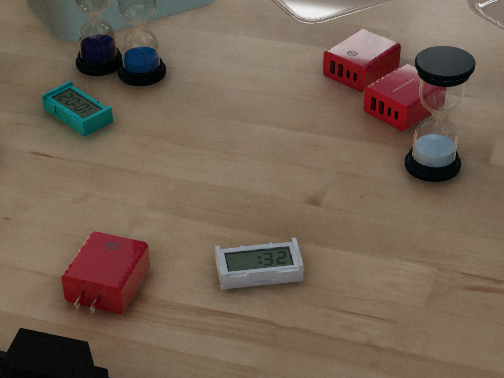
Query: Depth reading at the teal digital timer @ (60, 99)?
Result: approximately 41.1 inches
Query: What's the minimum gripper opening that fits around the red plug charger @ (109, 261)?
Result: approximately 2.0 inches
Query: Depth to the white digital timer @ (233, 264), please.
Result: approximately 34.0 inches
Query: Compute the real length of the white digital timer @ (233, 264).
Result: approximately 2.5 inches
